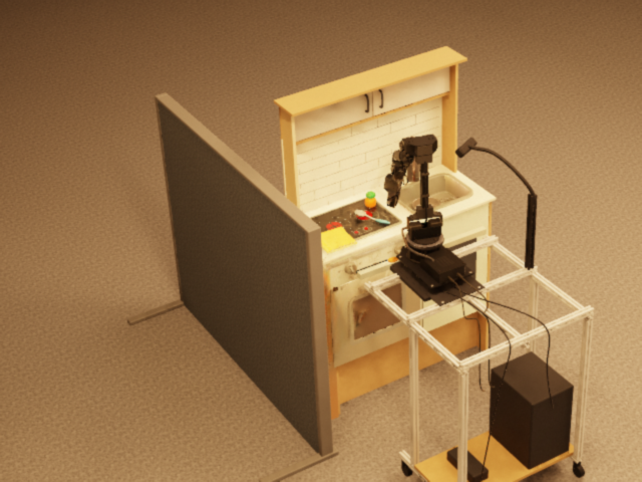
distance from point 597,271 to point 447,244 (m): 1.15
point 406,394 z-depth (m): 4.57
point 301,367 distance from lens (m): 4.21
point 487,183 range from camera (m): 5.69
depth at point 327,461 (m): 4.31
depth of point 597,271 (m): 5.11
